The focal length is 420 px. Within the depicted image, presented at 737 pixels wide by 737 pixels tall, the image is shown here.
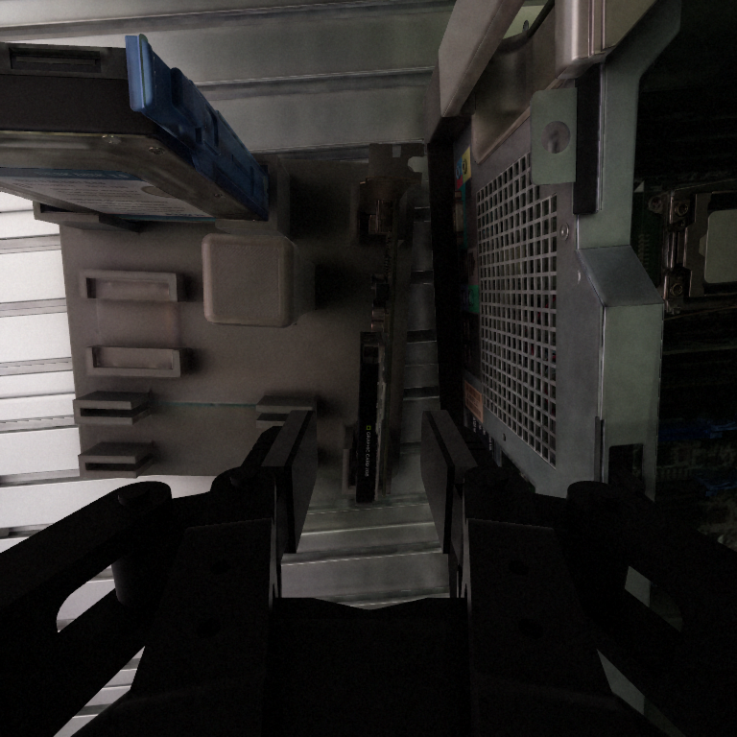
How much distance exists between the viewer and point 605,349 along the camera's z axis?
0.112m

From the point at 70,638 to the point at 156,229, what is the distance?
245 mm

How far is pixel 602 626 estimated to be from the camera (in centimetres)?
7.2

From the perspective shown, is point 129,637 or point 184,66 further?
point 184,66

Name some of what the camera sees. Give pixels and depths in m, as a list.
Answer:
- gpu (391, 171): 0.144 m

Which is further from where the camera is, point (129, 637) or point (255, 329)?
point (255, 329)

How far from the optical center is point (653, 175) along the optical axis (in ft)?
0.808

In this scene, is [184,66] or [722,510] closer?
[184,66]

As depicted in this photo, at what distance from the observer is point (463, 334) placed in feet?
0.848

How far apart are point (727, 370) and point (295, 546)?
0.960ft

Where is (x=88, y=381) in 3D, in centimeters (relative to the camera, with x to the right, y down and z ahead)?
(-18.6, 0.9, 27.6)

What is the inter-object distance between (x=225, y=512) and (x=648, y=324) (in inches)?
4.44

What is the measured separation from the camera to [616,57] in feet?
0.369

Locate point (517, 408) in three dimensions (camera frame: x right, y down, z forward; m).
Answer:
(0.064, 0.017, 0.179)

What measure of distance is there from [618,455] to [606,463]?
12 mm

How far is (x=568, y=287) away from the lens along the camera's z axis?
128mm

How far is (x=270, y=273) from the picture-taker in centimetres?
13.1

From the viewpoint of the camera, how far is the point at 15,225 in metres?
0.264
